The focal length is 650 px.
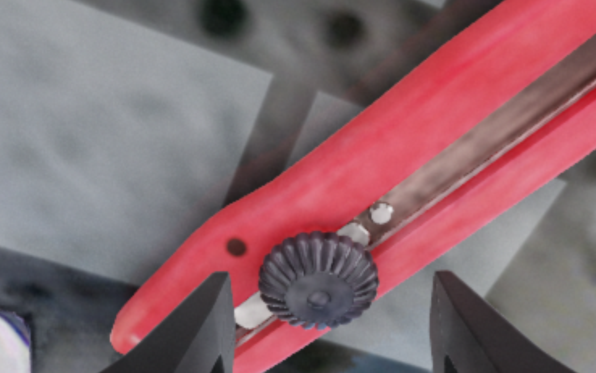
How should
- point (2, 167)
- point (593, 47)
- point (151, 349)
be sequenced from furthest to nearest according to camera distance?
point (2, 167), point (593, 47), point (151, 349)

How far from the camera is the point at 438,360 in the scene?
109 mm

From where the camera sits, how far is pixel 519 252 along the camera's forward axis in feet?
0.448

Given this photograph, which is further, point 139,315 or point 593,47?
point 139,315

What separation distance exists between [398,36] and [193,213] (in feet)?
0.175

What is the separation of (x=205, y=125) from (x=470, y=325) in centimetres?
6.1

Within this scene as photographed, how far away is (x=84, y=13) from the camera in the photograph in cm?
11.1

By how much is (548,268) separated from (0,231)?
11.5cm

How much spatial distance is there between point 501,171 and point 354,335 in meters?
0.058

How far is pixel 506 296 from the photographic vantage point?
143 mm

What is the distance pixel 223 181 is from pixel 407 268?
0.039 metres

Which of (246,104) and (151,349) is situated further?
(246,104)

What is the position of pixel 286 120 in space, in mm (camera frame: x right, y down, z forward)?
(-2, -12, 121)

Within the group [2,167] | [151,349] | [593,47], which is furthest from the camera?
[2,167]

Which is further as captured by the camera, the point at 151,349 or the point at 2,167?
the point at 2,167

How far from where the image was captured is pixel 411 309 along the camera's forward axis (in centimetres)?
14.5

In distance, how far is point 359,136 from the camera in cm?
11.1

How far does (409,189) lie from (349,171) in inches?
0.53

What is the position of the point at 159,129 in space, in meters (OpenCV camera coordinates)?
(-0.026, -0.011, 0.122)

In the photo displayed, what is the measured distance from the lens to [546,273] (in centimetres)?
14.0

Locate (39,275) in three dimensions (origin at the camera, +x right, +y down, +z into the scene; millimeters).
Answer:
(-56, 19, 142)

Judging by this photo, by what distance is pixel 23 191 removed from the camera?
130mm

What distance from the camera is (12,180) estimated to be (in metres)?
0.129
